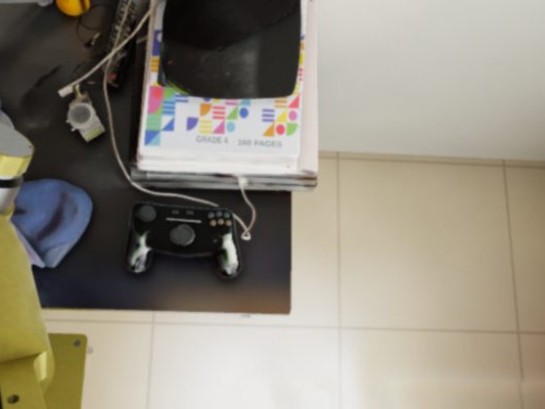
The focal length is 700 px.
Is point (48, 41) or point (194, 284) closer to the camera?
point (194, 284)

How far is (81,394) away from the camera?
4.534 feet

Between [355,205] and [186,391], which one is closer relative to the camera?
[186,391]

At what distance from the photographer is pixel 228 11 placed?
967 millimetres

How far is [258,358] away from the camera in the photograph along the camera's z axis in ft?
5.603

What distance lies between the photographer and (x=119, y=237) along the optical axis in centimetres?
100.5

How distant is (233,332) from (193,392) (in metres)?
0.169

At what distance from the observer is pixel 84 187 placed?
3.358 feet

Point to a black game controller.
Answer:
(176, 231)

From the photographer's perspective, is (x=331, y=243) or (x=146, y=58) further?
(x=331, y=243)

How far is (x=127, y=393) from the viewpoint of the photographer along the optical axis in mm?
1660

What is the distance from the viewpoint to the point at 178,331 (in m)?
1.712

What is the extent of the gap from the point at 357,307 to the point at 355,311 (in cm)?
1.2

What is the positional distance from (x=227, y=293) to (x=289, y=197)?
17.1 cm

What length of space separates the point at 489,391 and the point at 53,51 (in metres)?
1.291

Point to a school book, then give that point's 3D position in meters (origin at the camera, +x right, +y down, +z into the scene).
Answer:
(290, 165), at (0.025, -0.054, 0.966)

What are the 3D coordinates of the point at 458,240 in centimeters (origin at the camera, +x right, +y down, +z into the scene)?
(49.0, 9.6, 183.8)

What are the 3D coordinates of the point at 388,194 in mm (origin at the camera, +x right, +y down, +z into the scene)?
(308, -26, 1860)

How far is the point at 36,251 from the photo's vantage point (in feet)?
3.188
